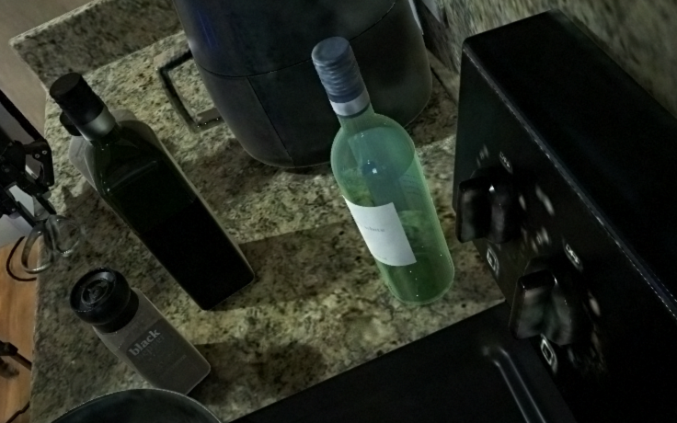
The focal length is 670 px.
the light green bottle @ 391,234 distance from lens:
0.597 meters
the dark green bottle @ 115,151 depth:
0.615 meters
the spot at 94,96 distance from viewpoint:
0.591 meters
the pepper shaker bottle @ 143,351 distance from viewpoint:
0.643 meters
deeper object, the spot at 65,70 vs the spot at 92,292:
the spot at 65,70
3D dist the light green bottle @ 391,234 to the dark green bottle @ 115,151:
0.262 meters
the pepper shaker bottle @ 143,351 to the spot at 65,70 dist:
0.735 meters
